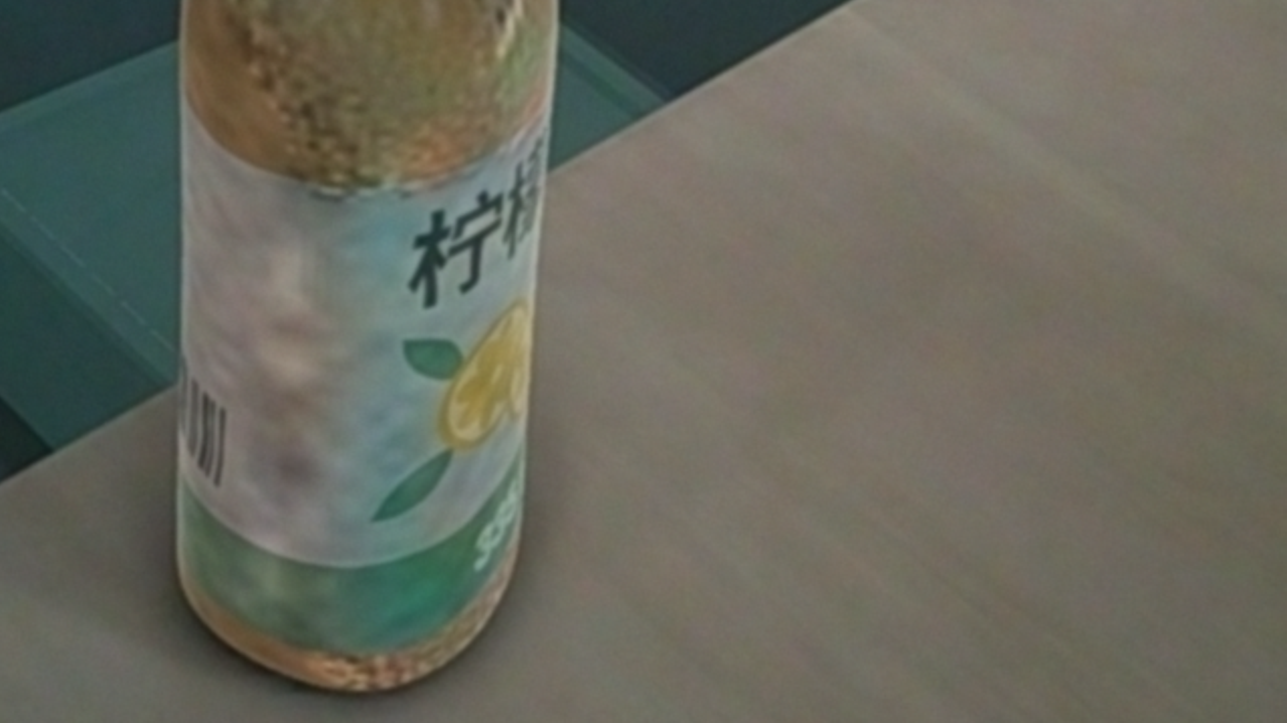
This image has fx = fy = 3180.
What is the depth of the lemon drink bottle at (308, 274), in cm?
54.4
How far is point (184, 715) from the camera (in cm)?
56.7
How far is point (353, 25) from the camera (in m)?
0.486
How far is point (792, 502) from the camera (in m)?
0.614
